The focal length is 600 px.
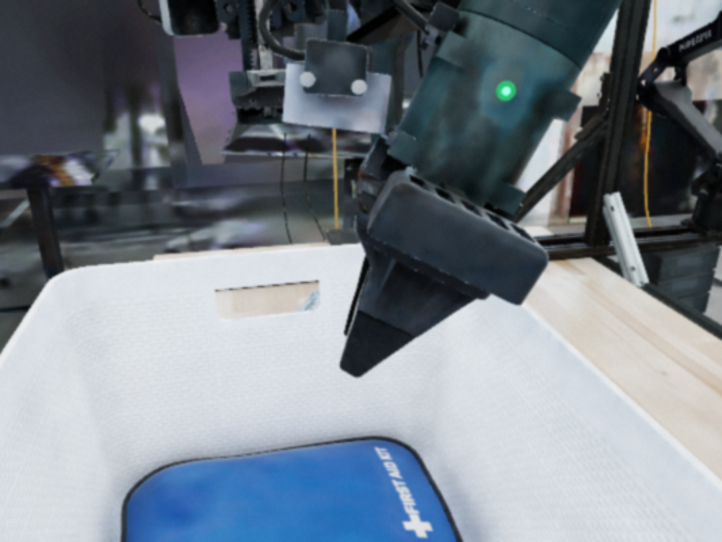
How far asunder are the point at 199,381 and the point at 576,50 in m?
0.362

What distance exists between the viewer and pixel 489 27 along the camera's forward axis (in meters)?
0.222

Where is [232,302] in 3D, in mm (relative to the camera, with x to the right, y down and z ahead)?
(-188, 46, 871)

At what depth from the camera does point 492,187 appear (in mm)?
239

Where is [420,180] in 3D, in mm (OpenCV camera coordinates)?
(20, -30, 201)

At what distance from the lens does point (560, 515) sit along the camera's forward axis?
0.328 meters

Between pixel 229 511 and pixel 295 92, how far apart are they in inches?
11.85

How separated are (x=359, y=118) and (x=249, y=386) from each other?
301 mm

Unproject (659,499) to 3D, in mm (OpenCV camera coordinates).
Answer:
(125, 96, 254)

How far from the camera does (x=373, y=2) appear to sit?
298mm

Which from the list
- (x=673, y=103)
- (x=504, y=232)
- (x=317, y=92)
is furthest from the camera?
(x=673, y=103)

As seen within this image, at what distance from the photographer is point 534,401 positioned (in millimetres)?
352

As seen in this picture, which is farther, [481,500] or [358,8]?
[358,8]

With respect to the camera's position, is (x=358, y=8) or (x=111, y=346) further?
(x=358, y=8)

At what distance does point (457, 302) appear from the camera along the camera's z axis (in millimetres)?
238

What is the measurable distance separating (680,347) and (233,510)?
1.959ft

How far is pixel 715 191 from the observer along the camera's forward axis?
1021mm

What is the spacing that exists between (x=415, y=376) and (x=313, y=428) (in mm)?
97

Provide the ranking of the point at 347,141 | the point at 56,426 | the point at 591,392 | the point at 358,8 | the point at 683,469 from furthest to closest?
the point at 347,141, the point at 358,8, the point at 56,426, the point at 591,392, the point at 683,469

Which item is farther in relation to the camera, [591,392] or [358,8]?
[358,8]

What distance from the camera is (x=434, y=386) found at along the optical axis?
506 millimetres

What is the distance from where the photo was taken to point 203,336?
45.8 centimetres

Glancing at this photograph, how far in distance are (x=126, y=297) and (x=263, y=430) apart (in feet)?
0.513
